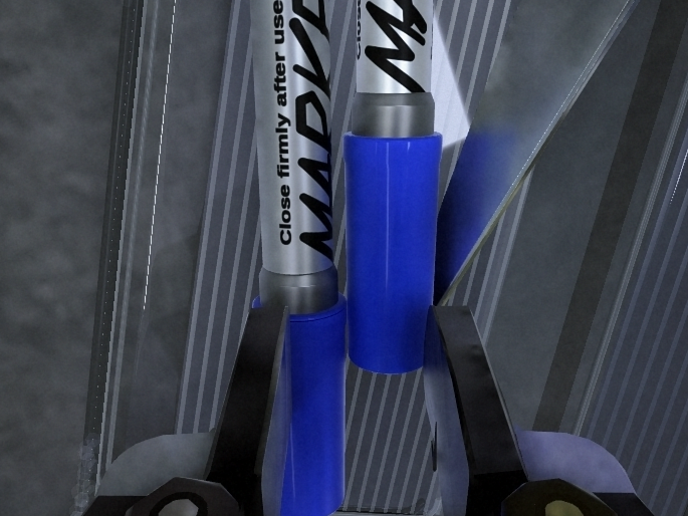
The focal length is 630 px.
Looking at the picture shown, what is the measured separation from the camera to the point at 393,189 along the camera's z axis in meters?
0.10

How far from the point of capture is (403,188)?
0.10m

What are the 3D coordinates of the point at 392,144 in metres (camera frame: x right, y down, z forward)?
(0.008, -0.018, 0.101)

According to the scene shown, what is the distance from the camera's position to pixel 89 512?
7.0 centimetres

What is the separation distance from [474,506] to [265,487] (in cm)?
2.4

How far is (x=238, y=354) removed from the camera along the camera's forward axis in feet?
0.30

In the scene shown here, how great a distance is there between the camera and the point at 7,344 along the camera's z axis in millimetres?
126

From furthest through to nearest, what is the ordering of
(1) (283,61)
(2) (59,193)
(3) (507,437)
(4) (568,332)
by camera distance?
(4) (568,332), (2) (59,193), (1) (283,61), (3) (507,437)

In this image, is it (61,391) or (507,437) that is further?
(61,391)

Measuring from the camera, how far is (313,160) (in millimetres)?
103

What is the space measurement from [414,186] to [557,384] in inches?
2.98

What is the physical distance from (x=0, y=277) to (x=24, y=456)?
4.2cm

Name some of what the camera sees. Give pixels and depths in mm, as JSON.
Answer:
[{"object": "blue capped marker", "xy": [300, 84], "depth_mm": 98}]

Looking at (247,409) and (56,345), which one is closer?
(247,409)

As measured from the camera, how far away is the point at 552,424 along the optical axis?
15.6 centimetres

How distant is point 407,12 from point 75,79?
0.205 ft

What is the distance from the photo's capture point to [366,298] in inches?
4.37

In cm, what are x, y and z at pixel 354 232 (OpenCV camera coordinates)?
(0.2, -0.4, 10.9)
